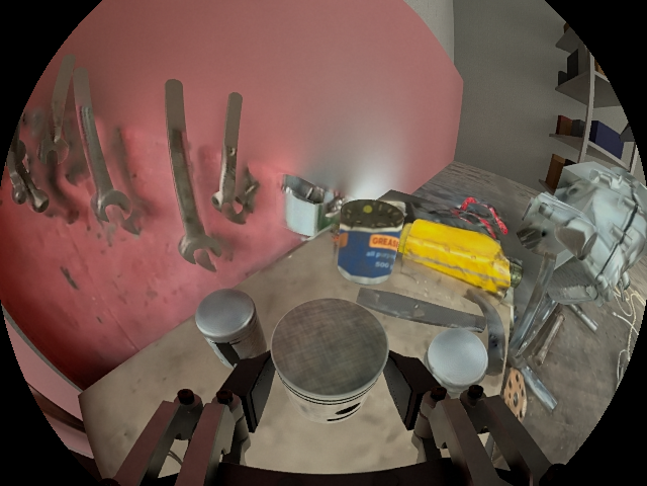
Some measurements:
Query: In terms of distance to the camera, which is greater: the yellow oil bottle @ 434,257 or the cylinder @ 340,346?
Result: Probably the yellow oil bottle.
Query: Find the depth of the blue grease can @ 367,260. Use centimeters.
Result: Close to 28.6 centimeters.
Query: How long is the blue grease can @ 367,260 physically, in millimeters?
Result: Maybe 125 millimeters.
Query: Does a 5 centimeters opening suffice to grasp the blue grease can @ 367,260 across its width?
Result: No.
